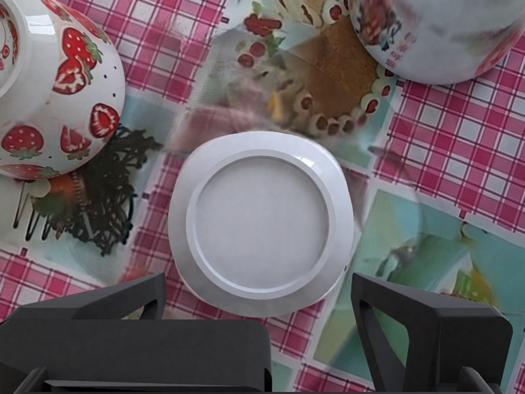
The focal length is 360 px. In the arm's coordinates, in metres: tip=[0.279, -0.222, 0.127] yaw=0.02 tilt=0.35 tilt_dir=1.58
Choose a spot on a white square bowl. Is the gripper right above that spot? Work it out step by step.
White square bowl: pixel (284, 198)
Where the gripper would land: (259, 268)
Error right in the picture ≈ 0.012 m
Error up in the picture ≈ 0.042 m
Picture right, in the arm's axes = (cos(yaw), sin(yaw)) = (cos(0.02), sin(0.02)) = (1.000, 0.020)
Picture up, in the arm's axes = (-sin(yaw), cos(yaw)) = (-0.020, 1.000)
Move = error right * picture right + error up * picture up = 0.012 * (1.000, 0.020) + 0.042 * (-0.020, 1.000) = (0.011, 0.042) m
Goal = tip + move = (0.279, -0.222) + (0.011, 0.042) = (0.290, -0.180) m
Length of the move = sqrt(0.011^2 + 0.042^2) = 0.043 m
Lined up (within 0.02 m)? 0.043 >= 0.02, so no
